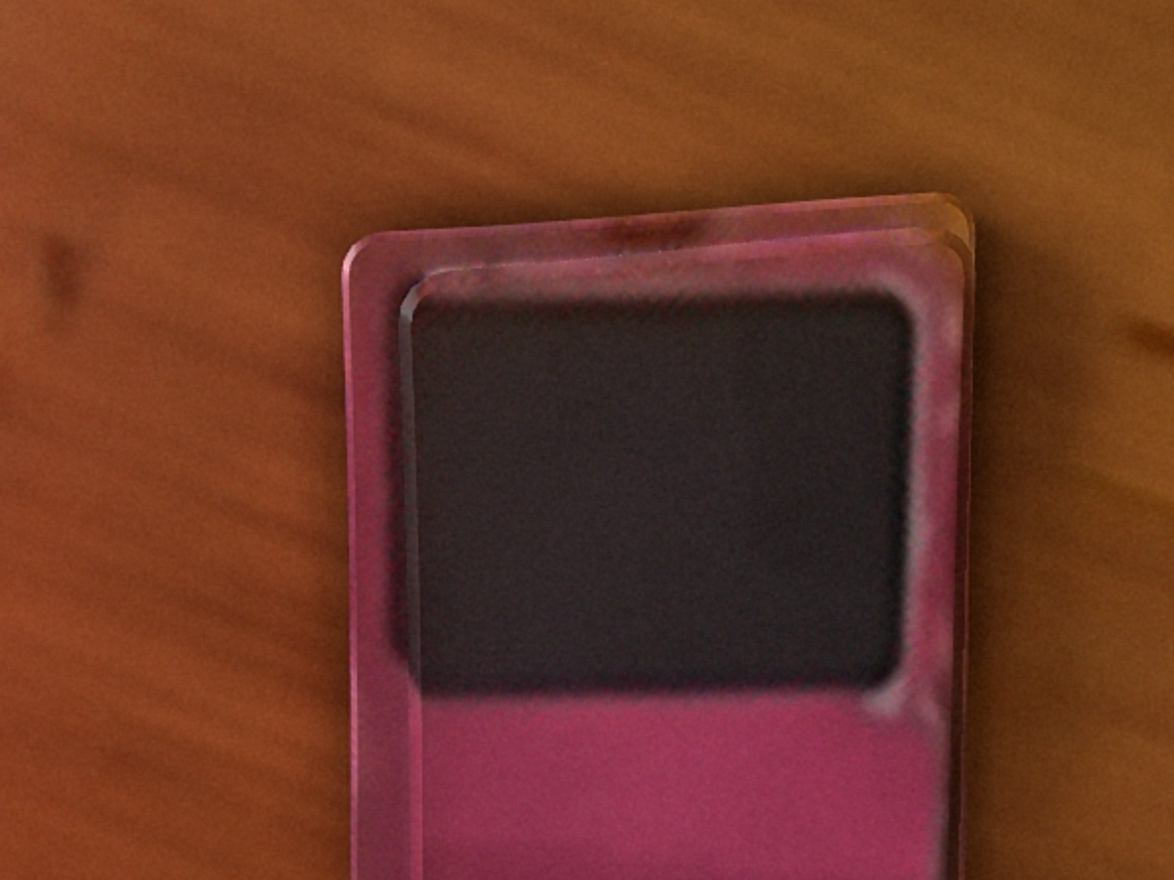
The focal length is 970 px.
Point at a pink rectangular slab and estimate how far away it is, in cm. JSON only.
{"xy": [774, 839], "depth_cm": 12.0}
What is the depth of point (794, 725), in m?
0.119
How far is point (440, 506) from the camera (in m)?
0.115
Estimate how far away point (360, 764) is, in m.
0.121
